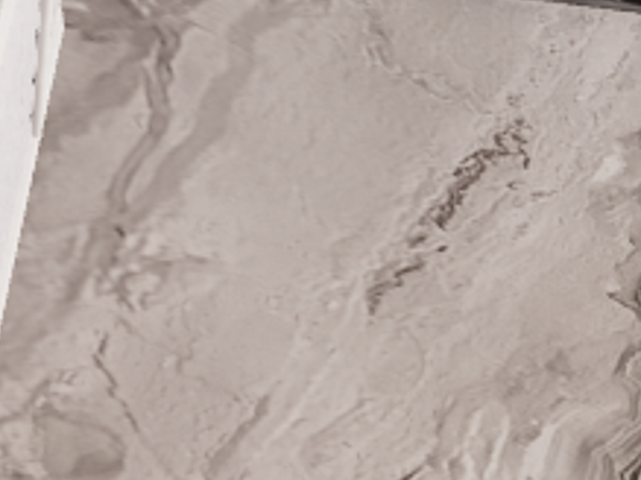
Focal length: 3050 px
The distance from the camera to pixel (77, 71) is 1165mm.
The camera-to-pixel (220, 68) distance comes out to 1174mm.
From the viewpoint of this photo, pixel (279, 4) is 1206mm away.
